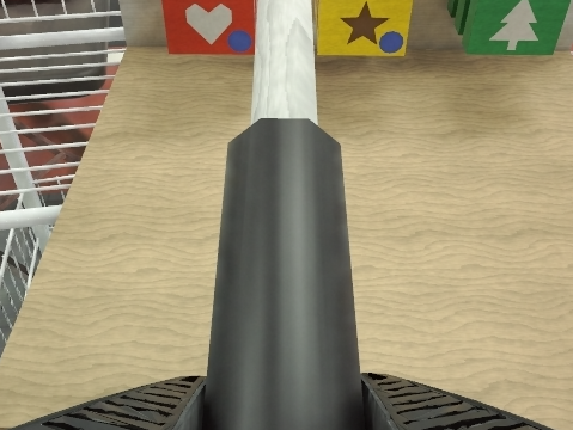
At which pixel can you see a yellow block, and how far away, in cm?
(377, 12), 43.3 cm

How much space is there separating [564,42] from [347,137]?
24.2cm

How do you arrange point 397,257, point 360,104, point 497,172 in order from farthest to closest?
point 360,104 → point 497,172 → point 397,257

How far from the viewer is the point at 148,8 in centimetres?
53.3

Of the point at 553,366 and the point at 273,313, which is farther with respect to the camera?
the point at 553,366

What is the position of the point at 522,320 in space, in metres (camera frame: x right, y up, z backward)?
(0.128, -0.058, -0.343)

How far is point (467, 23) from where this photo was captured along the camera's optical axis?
457 millimetres

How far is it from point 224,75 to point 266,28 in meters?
0.374

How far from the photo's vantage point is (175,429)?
80mm

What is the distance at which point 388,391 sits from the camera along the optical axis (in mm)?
94

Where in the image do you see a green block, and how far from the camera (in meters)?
(500,8), 0.434 meters

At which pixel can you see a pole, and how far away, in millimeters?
[269, 417], 86 millimeters

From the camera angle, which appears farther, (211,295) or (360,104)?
(360,104)

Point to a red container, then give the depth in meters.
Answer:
(217,7), 0.431 meters

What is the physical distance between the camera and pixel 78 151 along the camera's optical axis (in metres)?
1.925

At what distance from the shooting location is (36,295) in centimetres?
35.2

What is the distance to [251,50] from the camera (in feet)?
1.490

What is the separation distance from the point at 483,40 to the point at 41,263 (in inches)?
13.32

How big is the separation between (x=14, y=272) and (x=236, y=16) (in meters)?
0.999

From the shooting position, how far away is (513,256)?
37.8 cm

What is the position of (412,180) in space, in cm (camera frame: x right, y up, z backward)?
(8.6, 2.3, -42.7)
